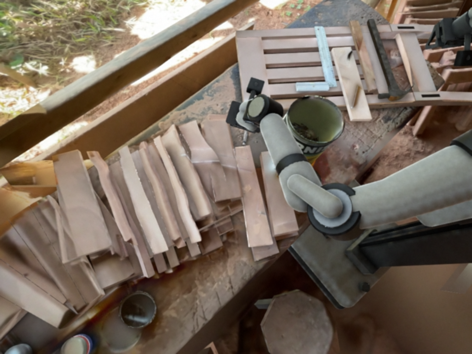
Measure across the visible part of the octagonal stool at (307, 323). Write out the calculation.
Actual span ≈ 23.7 cm
Opposite edges: (263, 336), (333, 317)
Span in the image = sqrt((333 - 263)^2 + (336 - 317)^2) = 73 px
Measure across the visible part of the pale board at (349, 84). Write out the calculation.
Actual span ≈ 7.2 cm
Opposite edges: (341, 87), (361, 81)
Span in the image = sqrt((361 - 341)^2 + (87 - 81)^2) = 21 px
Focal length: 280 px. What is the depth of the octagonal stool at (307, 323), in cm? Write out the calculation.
Depth = focal length * actual span / span in the image = 280 * 23.7 / 73 = 90.9 cm
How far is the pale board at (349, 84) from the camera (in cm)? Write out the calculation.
Depth = focal length * actual span / span in the image = 280 * 7.2 / 21 = 96.0 cm
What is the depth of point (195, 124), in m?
0.91
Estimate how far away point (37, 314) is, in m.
0.71
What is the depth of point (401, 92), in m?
0.97
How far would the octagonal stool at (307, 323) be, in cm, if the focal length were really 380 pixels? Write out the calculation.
Depth = focal length * actual span / span in the image = 380 * 23.7 / 73 = 123.4 cm
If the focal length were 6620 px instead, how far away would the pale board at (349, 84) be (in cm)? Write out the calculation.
Depth = focal length * actual span / span in the image = 6620 * 7.2 / 21 = 2269.7 cm
